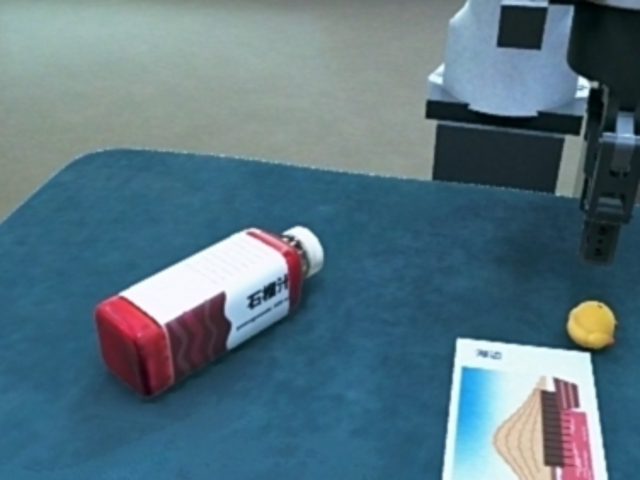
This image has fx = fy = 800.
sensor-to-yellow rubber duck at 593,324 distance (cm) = 57.8
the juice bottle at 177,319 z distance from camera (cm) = 52.8
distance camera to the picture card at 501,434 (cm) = 51.7
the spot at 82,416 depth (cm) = 52.9
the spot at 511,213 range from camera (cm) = 75.2
